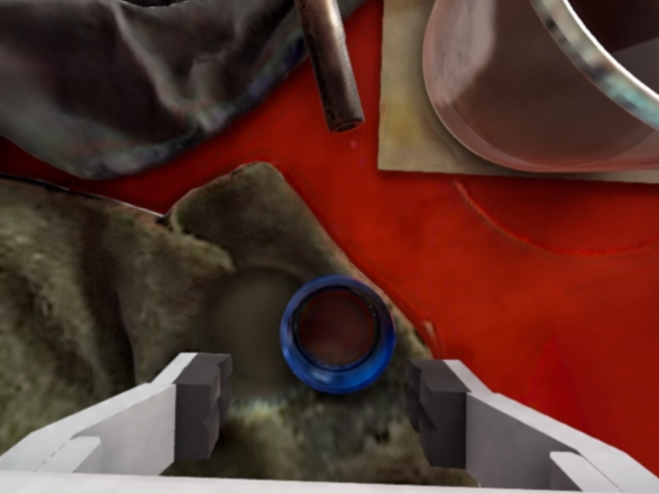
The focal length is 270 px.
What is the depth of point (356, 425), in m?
0.092
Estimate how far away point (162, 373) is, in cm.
6.8
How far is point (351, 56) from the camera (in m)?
0.113
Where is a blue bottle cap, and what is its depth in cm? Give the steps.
Location: (326, 344)
Endpoints: (286, 308), (389, 360)
Span in pixels = √((389 − 286)² + (360 − 308)²) = 115 px
Physical span ≈ 4.1 cm
Depth = focal length × physical span ÷ span in pixels = 270 × 4.1 ÷ 115 = 9.6 cm
